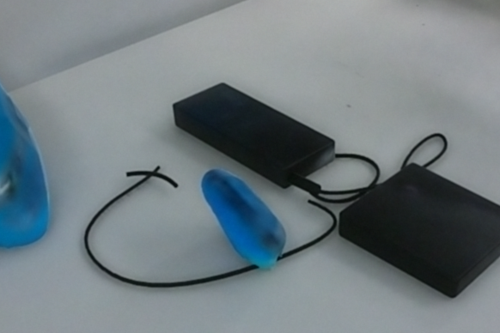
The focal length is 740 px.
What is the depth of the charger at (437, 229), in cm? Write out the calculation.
Actual size ~ 14.9 cm
Endpoints: (368, 191), (494, 261)
Size in pixels = sqrt((494 - 368)**2 + (261 - 191)**2) = 144 px
Depth = focal length * actual size / size in pixels = 740 * 14.9 / 144 = 76.6 cm
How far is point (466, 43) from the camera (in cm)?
111.1
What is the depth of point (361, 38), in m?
1.129
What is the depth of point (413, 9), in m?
1.202
